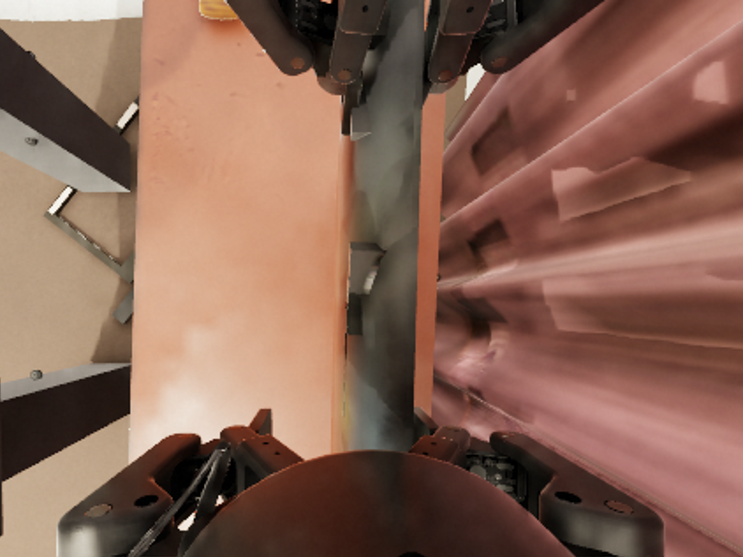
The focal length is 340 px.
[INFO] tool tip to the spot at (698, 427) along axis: 0.9 in
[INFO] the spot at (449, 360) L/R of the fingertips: Right
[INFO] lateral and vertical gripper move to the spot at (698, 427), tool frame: Right 8.9 in, down 0.5 in
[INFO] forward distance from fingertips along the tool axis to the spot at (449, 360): 14.1 in
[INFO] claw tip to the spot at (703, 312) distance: 9.0 in
